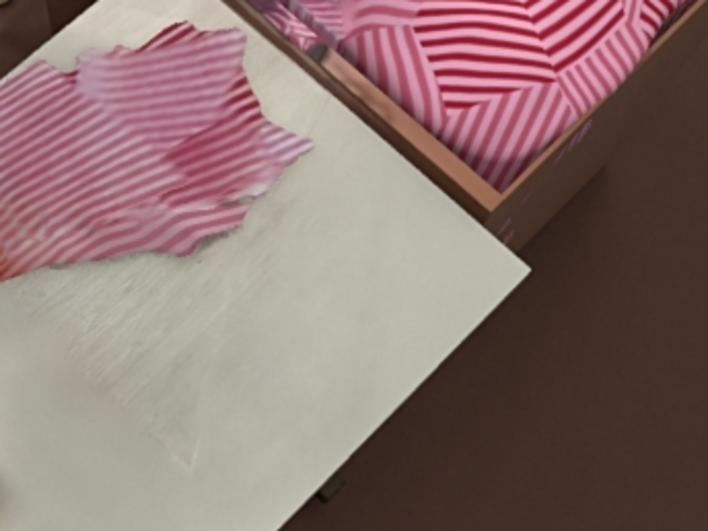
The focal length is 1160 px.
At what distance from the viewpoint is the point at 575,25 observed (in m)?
1.318

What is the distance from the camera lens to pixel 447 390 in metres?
1.968

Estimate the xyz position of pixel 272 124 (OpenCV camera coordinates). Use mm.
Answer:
(-90, -153, 1266)

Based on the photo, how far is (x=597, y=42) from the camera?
4.341ft

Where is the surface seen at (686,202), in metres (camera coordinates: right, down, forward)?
(0.591, -0.109, 2.169)

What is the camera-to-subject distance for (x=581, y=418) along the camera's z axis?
1985mm

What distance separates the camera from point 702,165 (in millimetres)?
2202

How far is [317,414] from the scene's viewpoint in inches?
45.47

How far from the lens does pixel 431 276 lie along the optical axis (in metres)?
1.229

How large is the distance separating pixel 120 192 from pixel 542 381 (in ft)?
3.336

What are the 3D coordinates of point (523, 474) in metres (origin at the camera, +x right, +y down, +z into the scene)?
(0.278, 0.346, 1.934)

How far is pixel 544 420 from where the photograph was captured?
197.4 cm

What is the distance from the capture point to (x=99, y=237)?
117.8 centimetres
